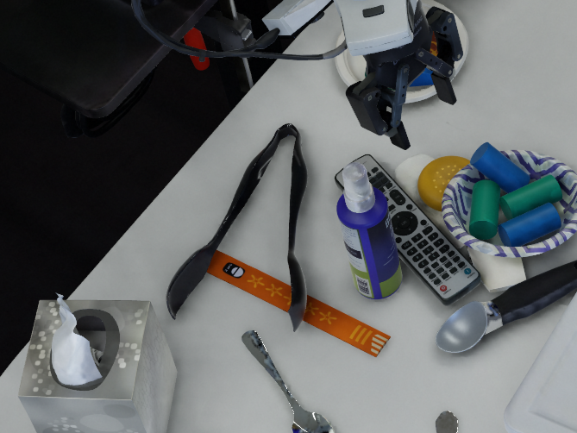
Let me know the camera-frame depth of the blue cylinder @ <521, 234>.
200 centimeters
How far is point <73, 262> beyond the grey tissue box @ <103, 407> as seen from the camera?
118 centimeters
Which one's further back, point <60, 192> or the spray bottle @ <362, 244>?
point <60, 192>
